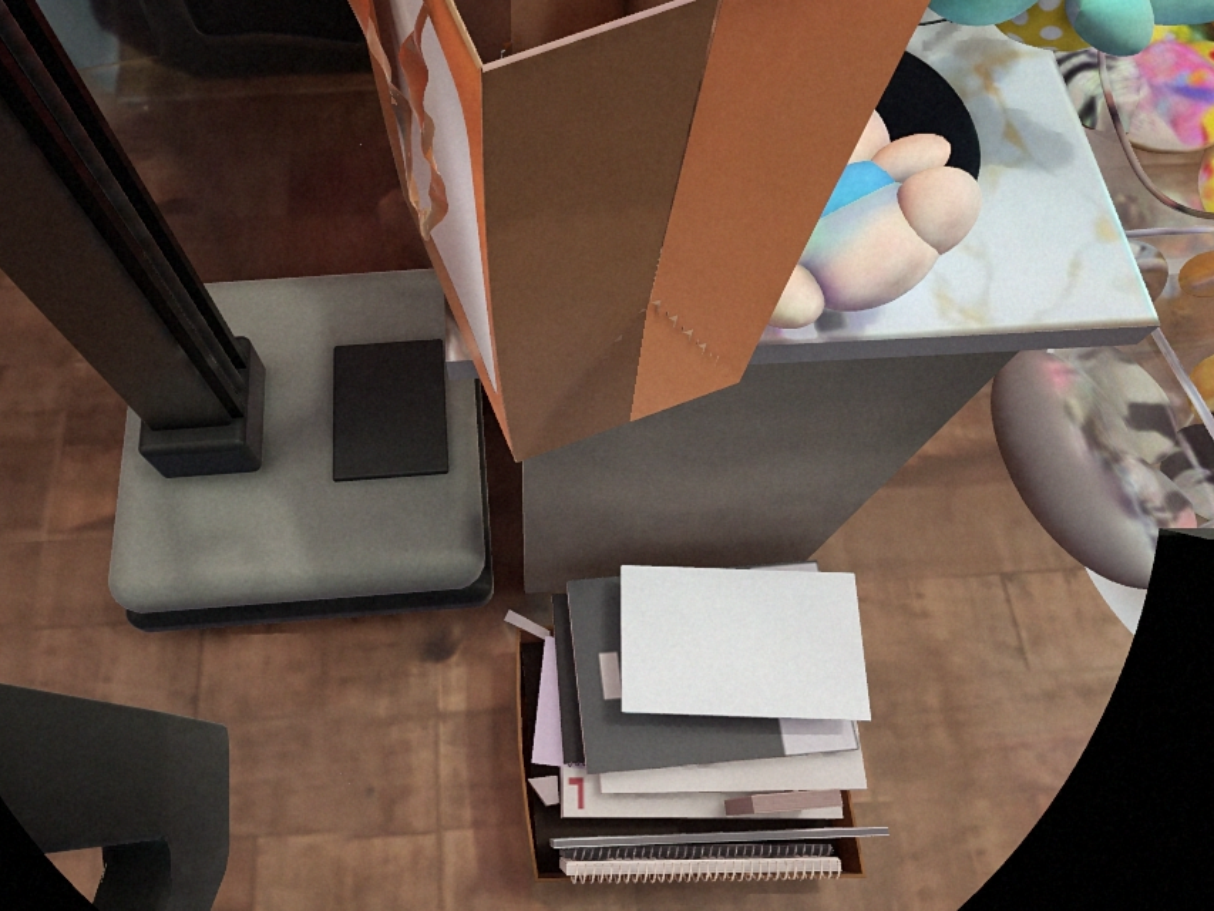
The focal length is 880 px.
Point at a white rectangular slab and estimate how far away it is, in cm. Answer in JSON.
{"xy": [810, 618], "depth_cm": 97.0}
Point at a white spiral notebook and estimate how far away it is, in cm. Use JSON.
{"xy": [782, 864], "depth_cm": 88.2}
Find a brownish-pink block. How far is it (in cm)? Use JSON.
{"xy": [733, 806], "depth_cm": 96.3}
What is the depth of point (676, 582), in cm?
98.6
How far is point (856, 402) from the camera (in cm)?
74.6
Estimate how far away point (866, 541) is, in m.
1.30
